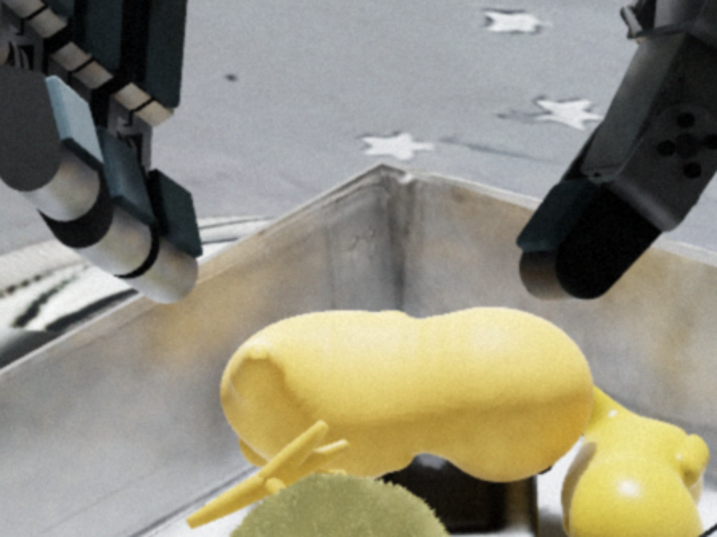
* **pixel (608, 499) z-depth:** 0.911 m
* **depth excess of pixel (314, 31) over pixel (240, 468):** 0.314 m
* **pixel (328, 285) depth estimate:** 1.008 m
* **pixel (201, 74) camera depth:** 1.257 m
